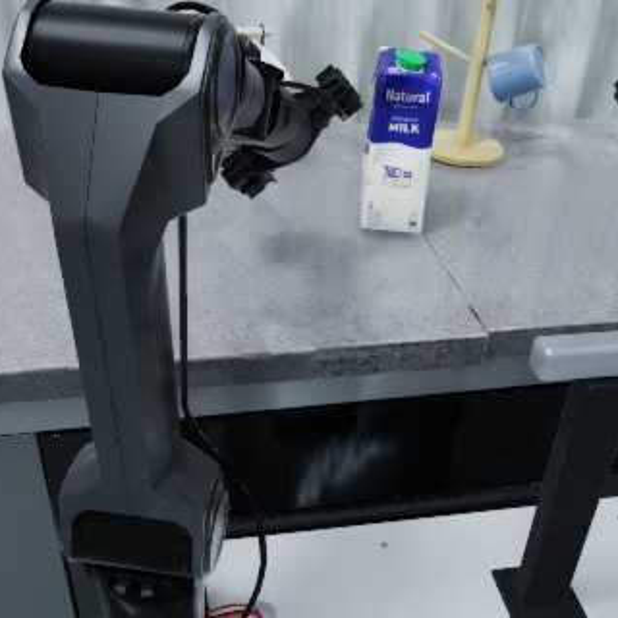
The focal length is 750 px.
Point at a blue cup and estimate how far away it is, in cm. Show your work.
Pixel: (506, 72)
Opposite edges: (490, 87), (548, 72)
Size in the image = √((548 − 490)² + (87 − 72)²) = 60 px
Physical size ≈ 8.5 cm
Distance = focal length × physical size ÷ size in the image = 750 × 8.5 ÷ 60 = 106.2 cm
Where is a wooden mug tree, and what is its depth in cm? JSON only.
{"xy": [477, 147], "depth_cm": 115.4}
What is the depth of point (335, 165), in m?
1.105
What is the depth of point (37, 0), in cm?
34.1
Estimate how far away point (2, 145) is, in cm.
111.0
